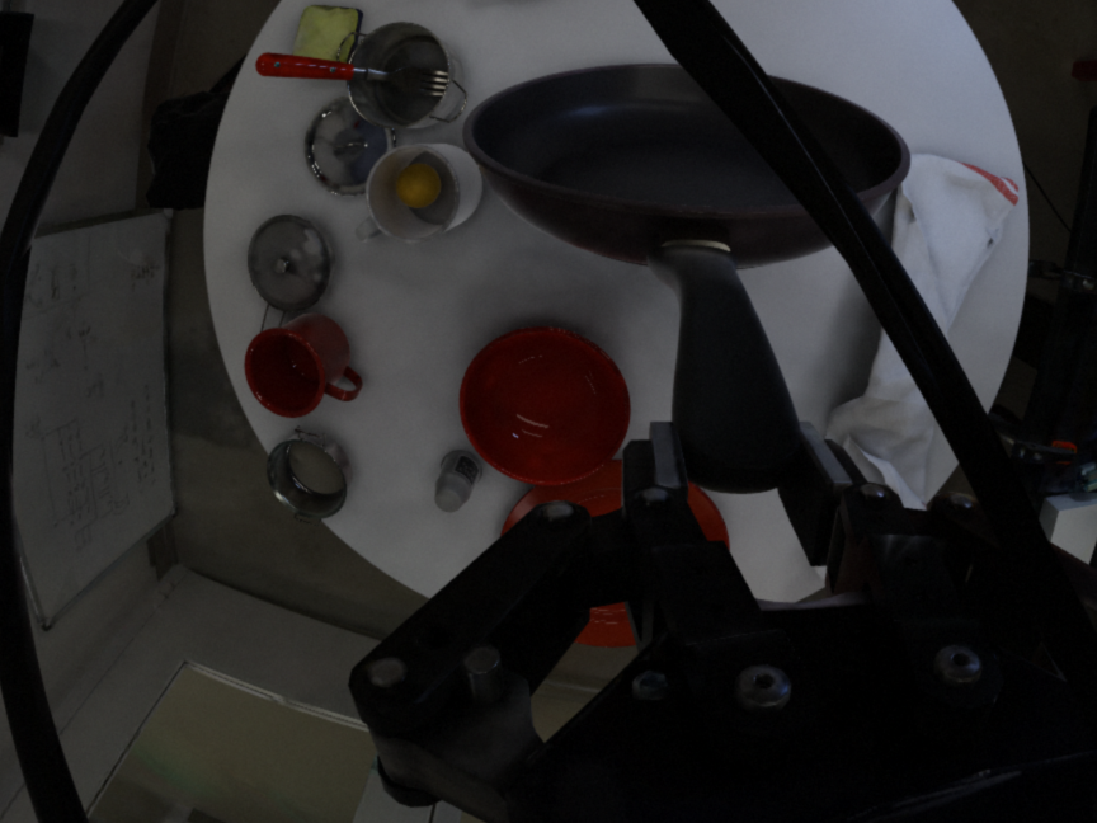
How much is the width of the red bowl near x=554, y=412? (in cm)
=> 16.2 centimeters
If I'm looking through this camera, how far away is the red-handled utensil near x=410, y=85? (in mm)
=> 533 millimeters
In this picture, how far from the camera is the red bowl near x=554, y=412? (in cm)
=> 65.7 centimeters
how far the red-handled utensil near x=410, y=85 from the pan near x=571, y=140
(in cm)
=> 16.0 centimeters
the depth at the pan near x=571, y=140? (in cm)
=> 52.9 centimeters
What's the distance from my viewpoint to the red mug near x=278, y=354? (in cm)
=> 62.2 centimeters
